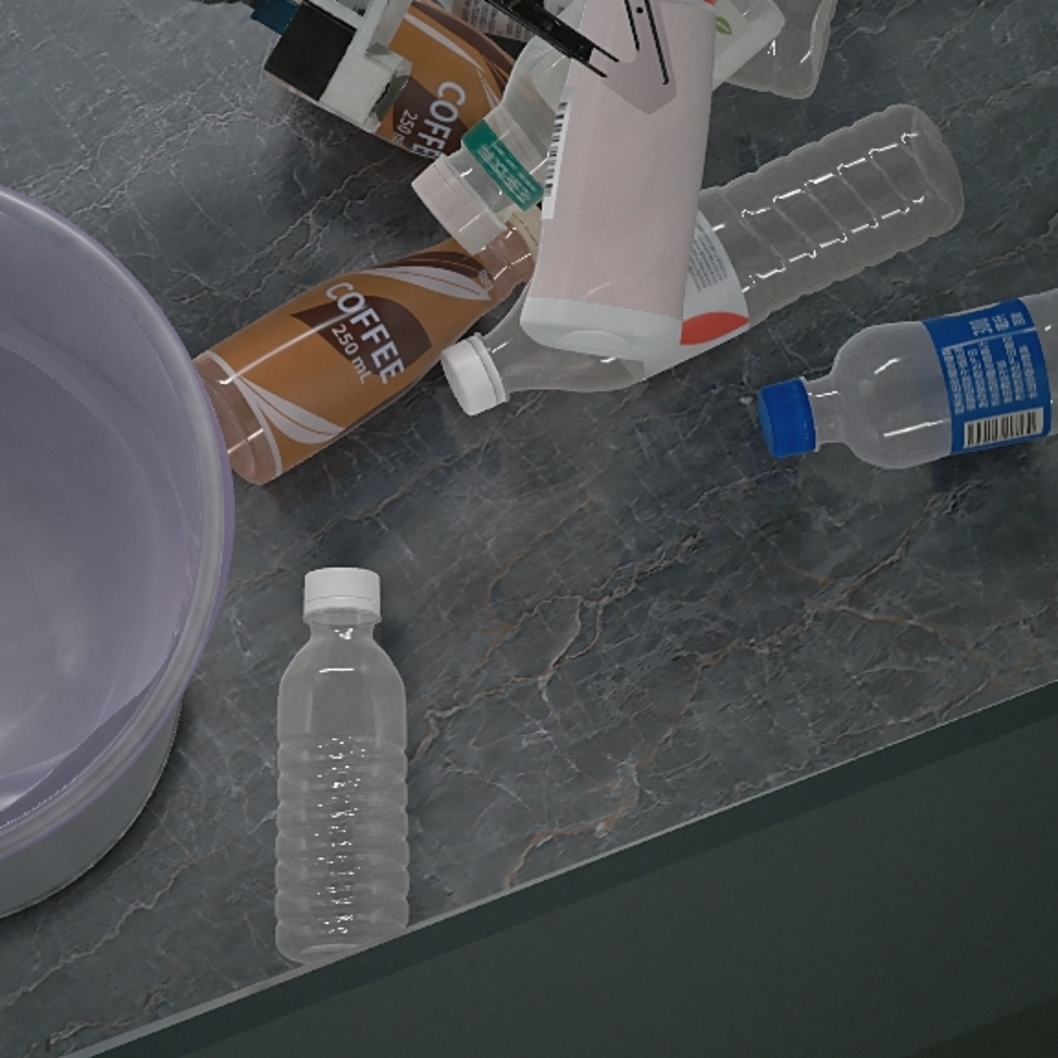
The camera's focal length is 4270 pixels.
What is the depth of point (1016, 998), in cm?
171.8
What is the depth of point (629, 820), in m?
1.754
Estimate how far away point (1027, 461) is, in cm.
178.8
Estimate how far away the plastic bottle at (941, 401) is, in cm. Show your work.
Physical size ≈ 5.7 cm
Edge pixels: (925, 319), (953, 455)
Apparent size = sqrt((953 - 925)^2 + (455 - 319)^2) = 139 px
Distance = focal length * physical size / apparent size = 4270 * 5.7 / 139 = 175.1 cm
